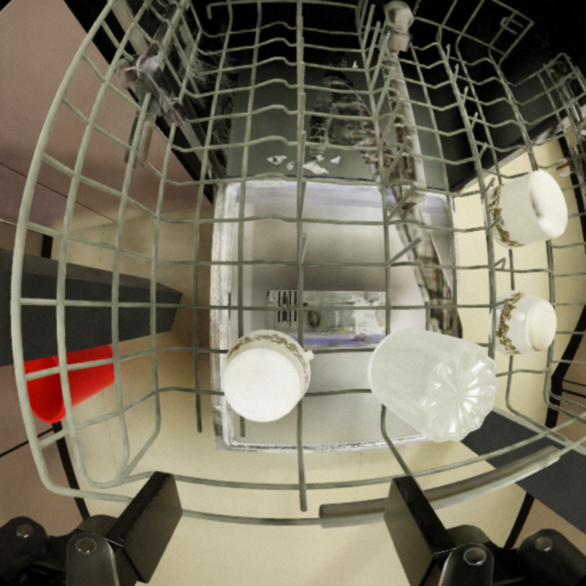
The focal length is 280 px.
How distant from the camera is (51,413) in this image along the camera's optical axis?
1.580 feet

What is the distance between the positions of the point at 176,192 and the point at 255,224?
245mm

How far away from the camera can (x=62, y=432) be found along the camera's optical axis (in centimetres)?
10.3

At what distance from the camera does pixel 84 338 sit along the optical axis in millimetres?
352

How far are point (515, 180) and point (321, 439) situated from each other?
563 millimetres

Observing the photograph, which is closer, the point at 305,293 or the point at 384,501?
the point at 384,501

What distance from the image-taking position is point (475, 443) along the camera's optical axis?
0.52m

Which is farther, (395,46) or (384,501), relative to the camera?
(395,46)

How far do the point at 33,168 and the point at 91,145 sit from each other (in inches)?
15.58

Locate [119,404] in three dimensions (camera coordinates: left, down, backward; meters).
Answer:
(0.114, 0.073, -0.150)

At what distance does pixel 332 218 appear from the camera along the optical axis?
0.56m

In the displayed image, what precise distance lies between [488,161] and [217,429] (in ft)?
2.64

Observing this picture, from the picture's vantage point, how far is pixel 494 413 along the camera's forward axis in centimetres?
50.7

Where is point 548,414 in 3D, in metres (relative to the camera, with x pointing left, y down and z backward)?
(-1.026, 0.486, -0.711)

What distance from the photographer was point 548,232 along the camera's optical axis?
162 millimetres

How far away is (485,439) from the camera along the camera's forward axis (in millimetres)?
494

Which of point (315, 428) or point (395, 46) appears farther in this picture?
point (315, 428)
